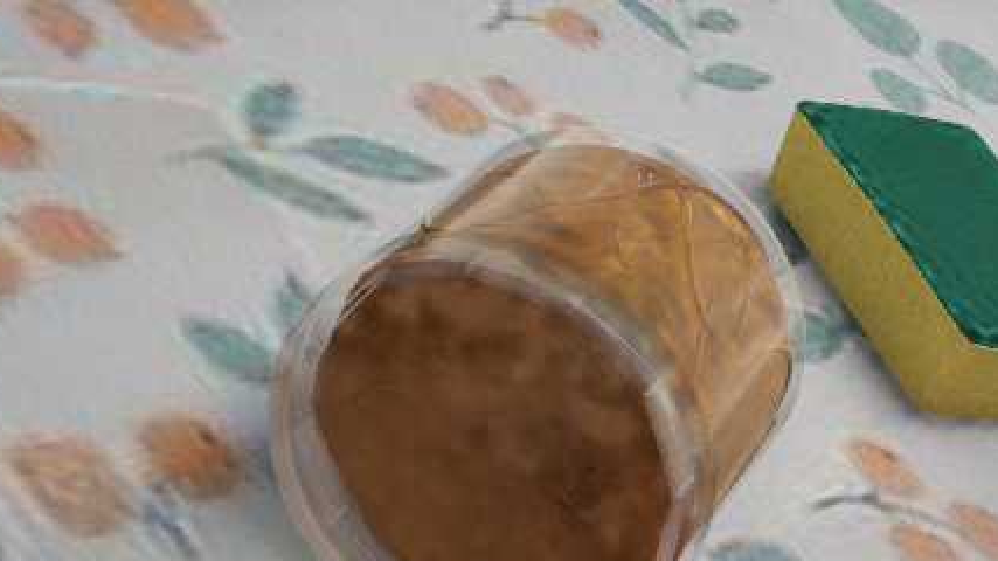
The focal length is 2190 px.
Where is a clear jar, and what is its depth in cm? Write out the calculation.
Location: (739, 319)
Edges: (491, 154), (787, 422)
Size in pixels = √((787 − 491)² + (422 − 154)²) = 399 px
Real size ≈ 7.7 cm
Depth = focal length × real size ÷ size in pixels = 2190 × 7.7 ÷ 399 = 42.3 cm
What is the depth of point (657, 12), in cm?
65.7
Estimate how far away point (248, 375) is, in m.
0.458
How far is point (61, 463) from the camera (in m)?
0.414
